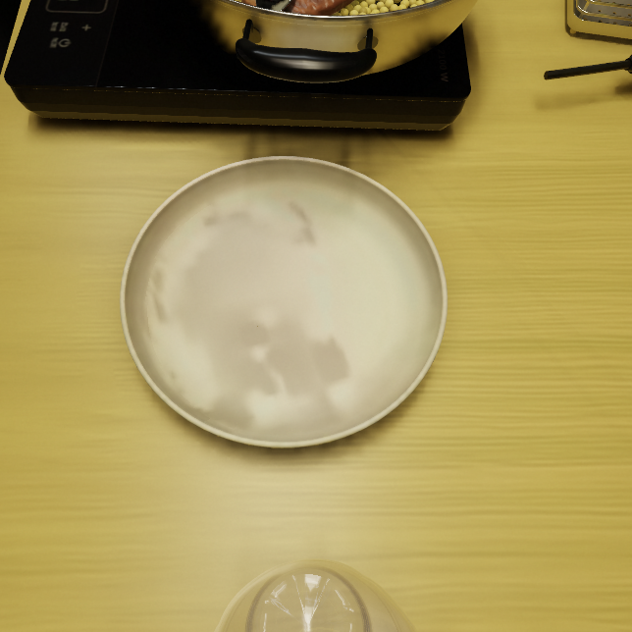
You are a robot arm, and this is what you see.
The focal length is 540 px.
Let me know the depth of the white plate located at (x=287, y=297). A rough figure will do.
roughly 38cm
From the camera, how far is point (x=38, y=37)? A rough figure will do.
roughly 41cm
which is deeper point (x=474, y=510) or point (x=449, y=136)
point (x=449, y=136)
